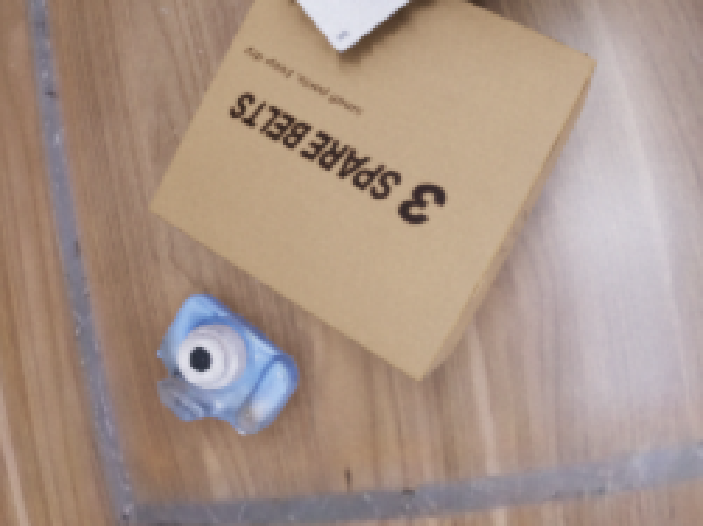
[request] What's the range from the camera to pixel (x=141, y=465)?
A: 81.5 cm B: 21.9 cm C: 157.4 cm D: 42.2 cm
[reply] D
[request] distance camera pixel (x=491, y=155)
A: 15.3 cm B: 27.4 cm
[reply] B
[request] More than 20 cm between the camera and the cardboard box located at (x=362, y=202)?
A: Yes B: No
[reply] A
